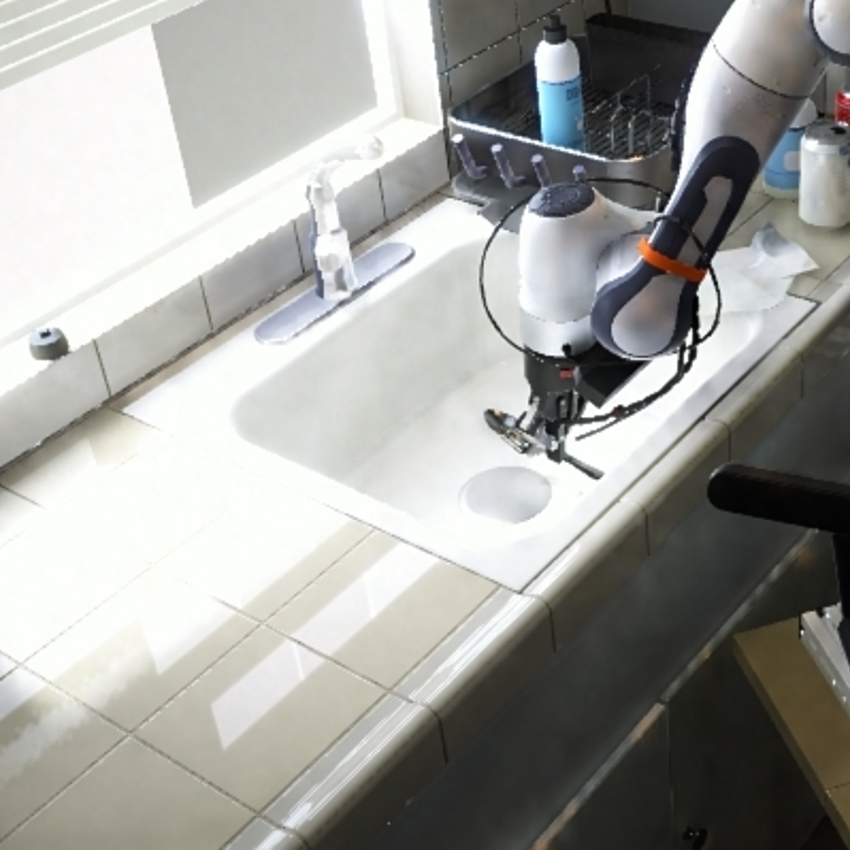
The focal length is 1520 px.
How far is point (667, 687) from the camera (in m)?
1.607
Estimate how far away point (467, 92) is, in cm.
202.8
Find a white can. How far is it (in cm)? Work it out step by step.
Position in the image: (821, 205)
Endpoints: (826, 229), (829, 121)
Size in pixels = sqrt((829 - 826)**2 + (229 - 121)**2) = 108 px
Actual size ~ 13.0 cm
Depth = focal length * actual size / size in pixels = 1520 * 13.0 / 108 = 183.0 cm
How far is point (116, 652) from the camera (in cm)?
133.6
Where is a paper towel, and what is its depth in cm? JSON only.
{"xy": [750, 284], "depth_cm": 175.8}
